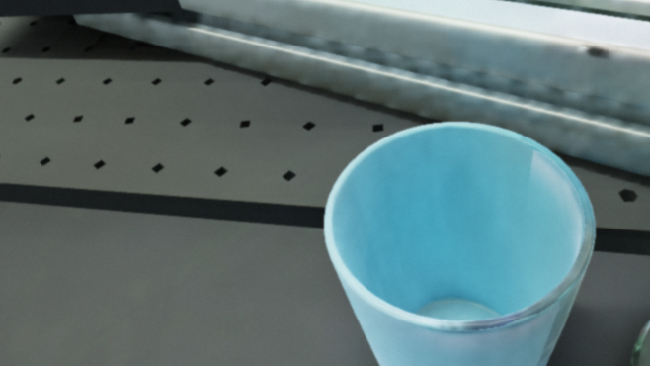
Operator: Give me the direct distance from the spot at (475, 58) to the light blue cup at (446, 216). (Unit: cm) Digits only.
Robot: 5.5
Operator: Of the spot at (508, 255) and the spot at (207, 140), which has the smaller depth?
Robot: spot at (508, 255)
Operator: distance from the spot at (207, 140) to the spot at (247, 133)? (Unit: cm) Digits only.
Robot: 1.5
Operator: distance camera the light blue cup at (446, 216)
(Unit: cm) Digits only.
Robot: 15.1
Operator: Check the photo: how much farther is the spot at (247, 133) than the spot at (238, 289)? (Unit: cm) Digits only.
Robot: 3.6
Operator: The spot at (467, 49) or the spot at (561, 168), which one's closer?
Robot: spot at (561, 168)
